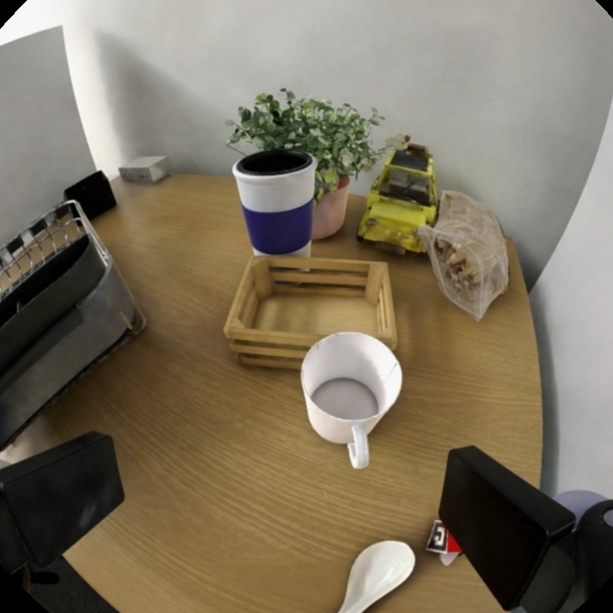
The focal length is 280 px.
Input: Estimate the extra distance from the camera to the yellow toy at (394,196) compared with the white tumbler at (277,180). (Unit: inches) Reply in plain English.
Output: Behind the white tumbler at (277,180), at a greater camera distance, sits the yellow toy at (394,196), by 5.8 inches.
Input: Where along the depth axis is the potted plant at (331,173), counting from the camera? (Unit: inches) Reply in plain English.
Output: From the lens, the potted plant at (331,173) is about 12.6 inches away.
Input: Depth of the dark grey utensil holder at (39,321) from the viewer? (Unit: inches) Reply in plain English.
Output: The camera depth at the dark grey utensil holder at (39,321) is 6.6 inches.
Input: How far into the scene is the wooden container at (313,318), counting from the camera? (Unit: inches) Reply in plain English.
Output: From the lens, the wooden container at (313,318) is about 13.0 inches away.
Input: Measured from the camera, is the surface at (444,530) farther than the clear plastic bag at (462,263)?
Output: no
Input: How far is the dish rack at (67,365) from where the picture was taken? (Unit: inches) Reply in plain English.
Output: The camera depth at the dish rack at (67,365) is 8.0 inches.
